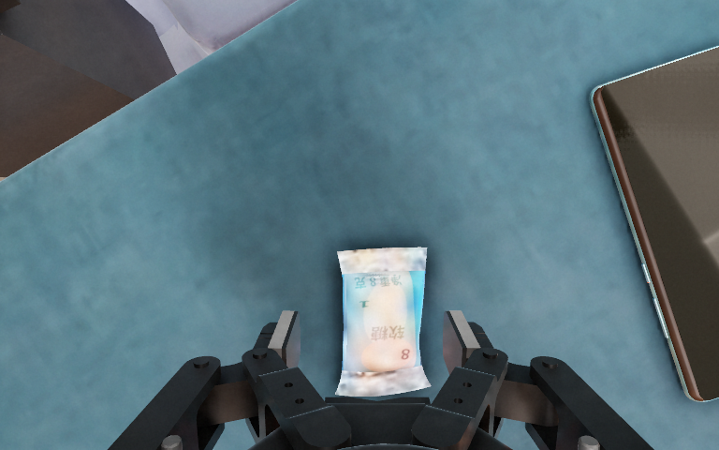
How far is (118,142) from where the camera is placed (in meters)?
0.250

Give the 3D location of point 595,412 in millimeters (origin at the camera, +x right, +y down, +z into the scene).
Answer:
(65, 52, 138)

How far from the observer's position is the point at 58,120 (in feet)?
1.220

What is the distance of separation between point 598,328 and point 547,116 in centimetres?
11.0

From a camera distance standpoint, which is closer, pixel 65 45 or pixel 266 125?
pixel 266 125

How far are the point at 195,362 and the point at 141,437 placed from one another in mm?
36

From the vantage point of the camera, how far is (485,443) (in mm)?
127

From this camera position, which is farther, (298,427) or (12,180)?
(12,180)

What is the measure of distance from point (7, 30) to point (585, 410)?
311 millimetres

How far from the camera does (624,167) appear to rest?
24.2 cm

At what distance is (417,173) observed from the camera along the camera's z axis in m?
0.251

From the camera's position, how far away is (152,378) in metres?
0.254

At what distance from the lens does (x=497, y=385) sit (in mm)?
154

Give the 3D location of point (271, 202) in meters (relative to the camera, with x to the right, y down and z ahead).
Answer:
(-0.045, -0.012, 0.251)

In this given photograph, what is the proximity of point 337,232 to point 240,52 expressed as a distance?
0.102 m

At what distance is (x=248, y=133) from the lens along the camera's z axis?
25.0cm

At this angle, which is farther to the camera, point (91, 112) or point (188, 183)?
point (91, 112)
